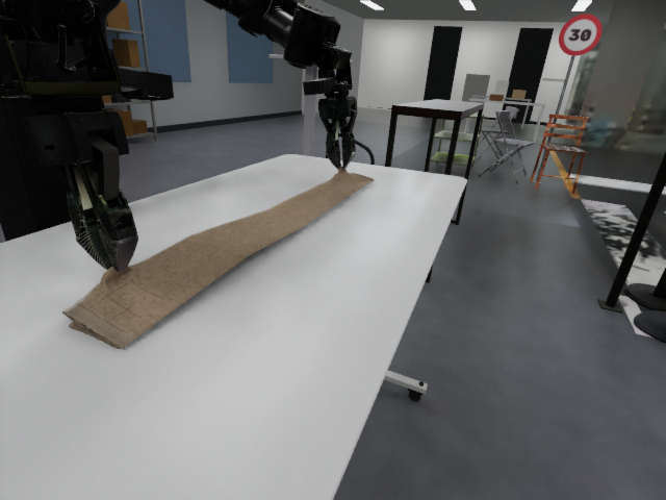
Operator: If I'm looking through this camera, how far away is the long brown towel seen at 168,273? Use inches. Format: JSON
Robot: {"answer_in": 19.1}
Operator: Point 263,283 is how far from the camera? Use inches. Format: JSON
Robot: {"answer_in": 20.2}
Operator: Quick one: depth of point 179,424? Use inches. Format: JSON
Robot: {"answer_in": 12.0}
Operator: In the actual world, the long brown towel seen at 168,273 is how far from point 263,283? Use inches. Format: JSON
Robot: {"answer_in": 4.7}
Operator: Tell me how far into the scene point 485,409 sits, measured from the camera. Use inches. Format: JSON
Robot: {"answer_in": 53.9}
Operator: what's the real distance point 224,257 to point 367,389
Use inches. Format: JSON
Robot: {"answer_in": 11.0}
Operator: Looking at this photo, what's the depth of point 318,274? Use inches. Format: JSON
Robot: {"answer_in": 21.5}
